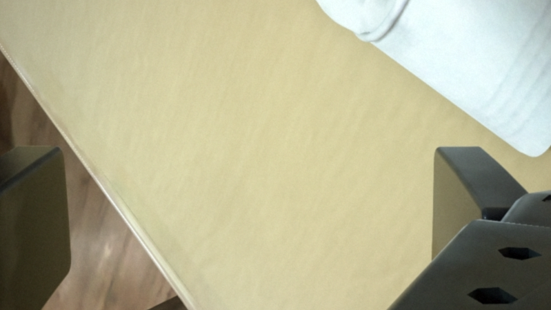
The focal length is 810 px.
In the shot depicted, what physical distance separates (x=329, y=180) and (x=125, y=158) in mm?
202

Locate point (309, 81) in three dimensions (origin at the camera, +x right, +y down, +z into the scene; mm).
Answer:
(18, -39, 425)

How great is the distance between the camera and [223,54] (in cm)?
47.4

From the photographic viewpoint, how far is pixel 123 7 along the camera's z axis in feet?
1.78

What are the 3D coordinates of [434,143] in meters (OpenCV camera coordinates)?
(0.073, -0.005, 0.372)

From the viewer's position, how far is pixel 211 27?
47.7 centimetres

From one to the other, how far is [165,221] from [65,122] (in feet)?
0.45

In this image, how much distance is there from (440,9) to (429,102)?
9.4 centimetres

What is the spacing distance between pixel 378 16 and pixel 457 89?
1.69 inches

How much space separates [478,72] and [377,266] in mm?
159

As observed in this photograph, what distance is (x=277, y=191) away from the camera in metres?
0.46

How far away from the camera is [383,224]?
0.41 meters

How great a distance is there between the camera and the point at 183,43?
0.50m

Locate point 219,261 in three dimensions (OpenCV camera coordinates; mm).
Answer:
(-36, 68, 518)

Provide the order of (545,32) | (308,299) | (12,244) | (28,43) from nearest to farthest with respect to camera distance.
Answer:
(12,244) → (545,32) → (308,299) → (28,43)

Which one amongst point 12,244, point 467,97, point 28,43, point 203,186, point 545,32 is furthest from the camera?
point 28,43

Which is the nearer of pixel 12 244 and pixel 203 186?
pixel 12 244

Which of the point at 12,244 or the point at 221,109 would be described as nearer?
the point at 12,244

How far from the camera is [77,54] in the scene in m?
0.60

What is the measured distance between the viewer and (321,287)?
45.0cm

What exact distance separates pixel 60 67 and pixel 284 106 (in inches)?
9.85

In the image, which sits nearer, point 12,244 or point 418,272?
point 12,244

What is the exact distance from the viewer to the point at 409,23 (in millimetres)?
293
